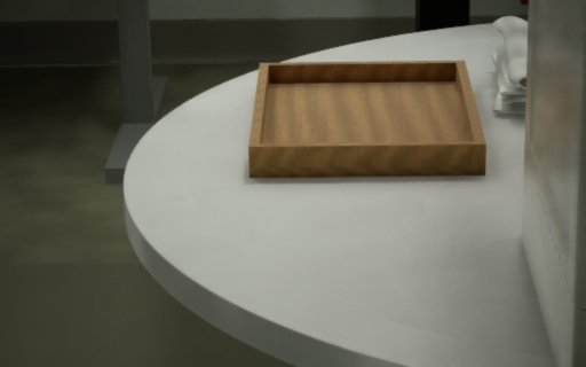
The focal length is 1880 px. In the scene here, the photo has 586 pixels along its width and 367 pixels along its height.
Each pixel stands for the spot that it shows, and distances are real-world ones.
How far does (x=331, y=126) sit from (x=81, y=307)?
5.433 feet

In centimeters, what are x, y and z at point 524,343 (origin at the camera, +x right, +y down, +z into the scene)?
(14.0, 9.6, 113.8)

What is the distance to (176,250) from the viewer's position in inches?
51.03

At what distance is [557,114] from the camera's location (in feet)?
3.648

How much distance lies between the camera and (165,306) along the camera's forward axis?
10.240 ft

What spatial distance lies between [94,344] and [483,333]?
6.186ft

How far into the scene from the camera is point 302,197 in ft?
4.575

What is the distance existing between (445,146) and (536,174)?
0.727ft

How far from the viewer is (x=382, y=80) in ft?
5.422

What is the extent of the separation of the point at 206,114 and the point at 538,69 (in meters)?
0.449

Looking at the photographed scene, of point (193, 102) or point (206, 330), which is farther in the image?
point (206, 330)

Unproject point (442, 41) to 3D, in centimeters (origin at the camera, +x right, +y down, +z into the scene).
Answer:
(14.4, -13.6, 181.2)

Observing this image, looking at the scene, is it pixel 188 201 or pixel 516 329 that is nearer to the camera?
pixel 516 329

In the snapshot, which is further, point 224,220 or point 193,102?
point 193,102

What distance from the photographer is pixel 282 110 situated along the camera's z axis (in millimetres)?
1578

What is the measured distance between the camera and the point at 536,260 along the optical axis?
1.214m

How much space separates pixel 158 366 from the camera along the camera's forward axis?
289.9 centimetres
